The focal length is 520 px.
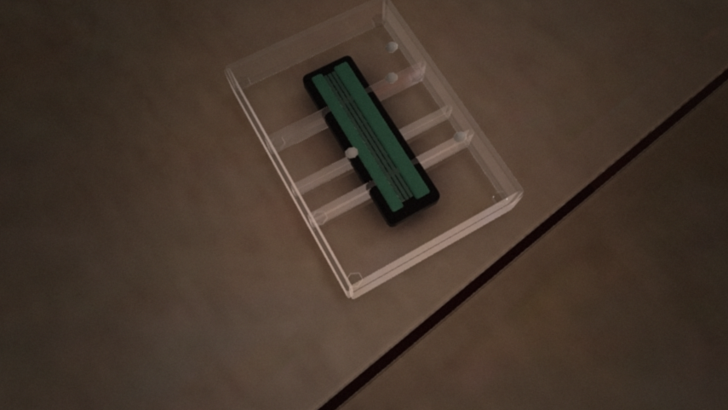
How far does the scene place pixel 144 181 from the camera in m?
0.117

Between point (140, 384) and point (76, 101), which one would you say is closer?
point (140, 384)

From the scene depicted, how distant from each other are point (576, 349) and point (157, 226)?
0.301 feet

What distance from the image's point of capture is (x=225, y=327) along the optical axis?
106 mm

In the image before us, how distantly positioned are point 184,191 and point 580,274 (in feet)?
0.289

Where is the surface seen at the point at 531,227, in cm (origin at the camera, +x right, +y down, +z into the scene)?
(3.7, 0.5, 11.3)

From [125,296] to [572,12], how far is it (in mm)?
125

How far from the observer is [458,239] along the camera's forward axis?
11.2 centimetres

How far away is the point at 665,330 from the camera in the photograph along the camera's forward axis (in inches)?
4.21

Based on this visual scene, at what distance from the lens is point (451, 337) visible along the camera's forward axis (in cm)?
10.7

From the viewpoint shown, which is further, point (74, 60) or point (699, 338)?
point (74, 60)

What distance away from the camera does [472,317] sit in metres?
0.108

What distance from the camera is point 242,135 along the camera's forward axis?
120mm

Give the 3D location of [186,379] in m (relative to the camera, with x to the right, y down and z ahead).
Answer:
(-0.035, 0.034, 0.103)

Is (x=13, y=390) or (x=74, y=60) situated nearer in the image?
(x=13, y=390)

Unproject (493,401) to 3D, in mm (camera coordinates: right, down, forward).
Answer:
(26, 39, 103)

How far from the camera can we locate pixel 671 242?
0.371 ft

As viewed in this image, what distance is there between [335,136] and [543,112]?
50mm

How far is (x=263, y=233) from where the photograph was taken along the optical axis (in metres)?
0.113

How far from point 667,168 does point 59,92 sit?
5.62 inches

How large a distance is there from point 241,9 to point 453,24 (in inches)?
2.10
